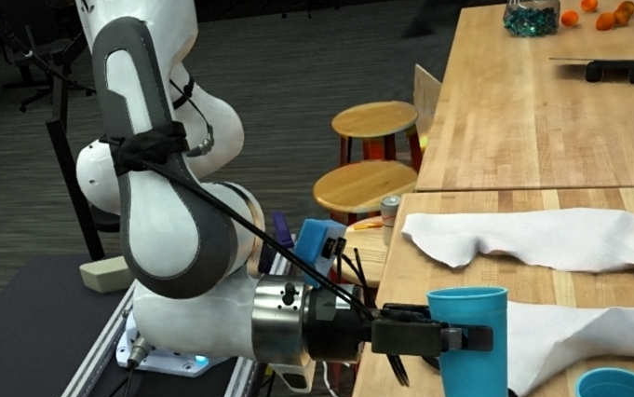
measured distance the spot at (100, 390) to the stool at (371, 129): 1683 mm
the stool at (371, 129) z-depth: 2531 mm
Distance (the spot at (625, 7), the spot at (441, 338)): 1983 mm
